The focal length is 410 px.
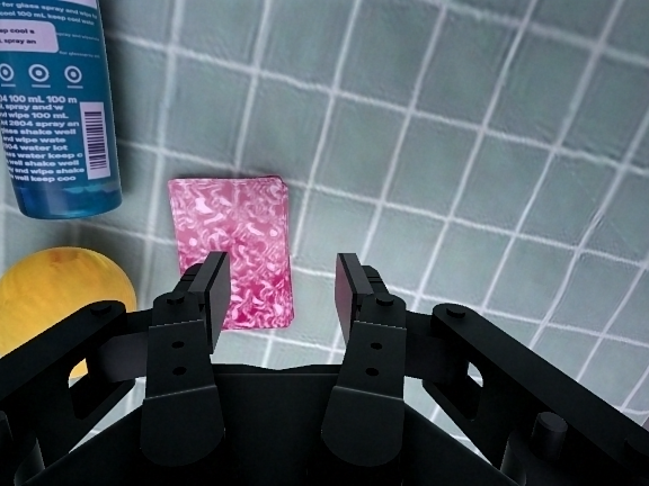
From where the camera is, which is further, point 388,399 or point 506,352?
point 506,352

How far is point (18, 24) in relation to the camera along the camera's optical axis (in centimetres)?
14.3

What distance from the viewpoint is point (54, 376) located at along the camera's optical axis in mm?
84

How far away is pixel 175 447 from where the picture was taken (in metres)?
0.06

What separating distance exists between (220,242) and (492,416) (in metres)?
0.15

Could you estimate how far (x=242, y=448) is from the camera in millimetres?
67

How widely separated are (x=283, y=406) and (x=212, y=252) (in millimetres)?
84

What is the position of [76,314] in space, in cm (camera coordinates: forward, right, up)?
(10.2, -6.4, -1.9)

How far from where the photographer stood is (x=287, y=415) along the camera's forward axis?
0.07 meters

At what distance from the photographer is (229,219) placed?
0.21 m

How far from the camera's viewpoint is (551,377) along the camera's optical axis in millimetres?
89

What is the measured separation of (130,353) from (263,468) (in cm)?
5.9

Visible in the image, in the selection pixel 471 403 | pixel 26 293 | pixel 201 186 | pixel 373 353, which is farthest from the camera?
pixel 201 186

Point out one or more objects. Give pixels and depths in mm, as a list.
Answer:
- playing card (284, 200): 210 mm
- blue spray bottle (67, 165): 162 mm

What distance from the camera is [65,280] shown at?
16.9 cm

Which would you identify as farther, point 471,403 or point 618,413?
point 471,403

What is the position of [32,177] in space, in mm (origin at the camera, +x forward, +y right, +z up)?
(160, -120, 27)
